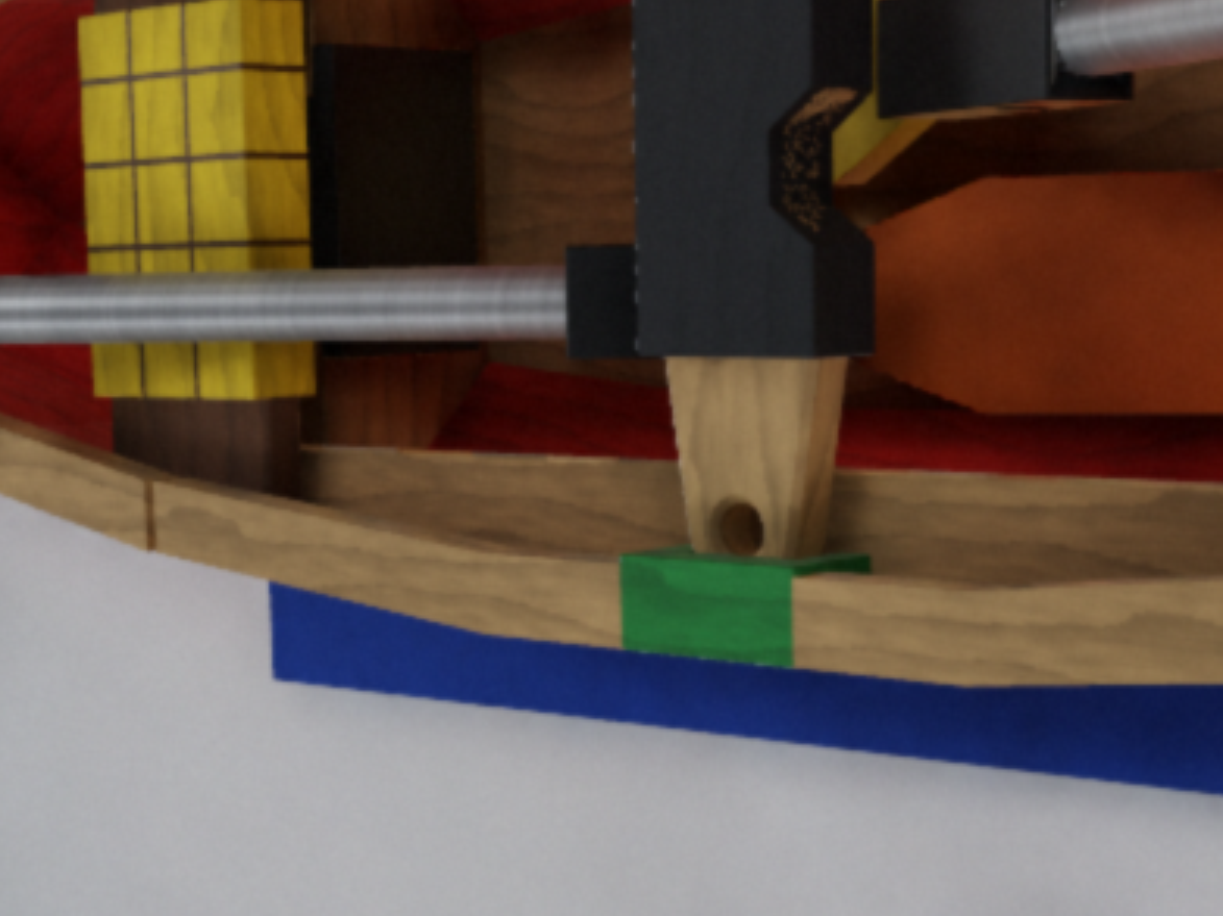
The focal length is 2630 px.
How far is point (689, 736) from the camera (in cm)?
33.4
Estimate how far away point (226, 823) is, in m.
0.401
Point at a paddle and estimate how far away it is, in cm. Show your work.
Position in the image: (1183, 304)
Edges: (1111, 172), (1111, 411)
Size in the image = 411 - 172 = 239 px
Real size ~ 2.4 cm
Distance from the camera = focal length * real size / size in the image = 2630 * 2.4 / 239 = 26.4 cm
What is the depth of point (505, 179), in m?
0.339
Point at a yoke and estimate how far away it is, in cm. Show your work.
Position in the image: (777, 79)
Edges: (634, 209), (835, 207)
Size in the image = sqrt((835 - 634)**2 + (209 - 207)**2) = 201 px
Real size ~ 2.0 cm
Distance from the camera = focal length * real size / size in the image = 2630 * 2.0 / 201 = 26.2 cm
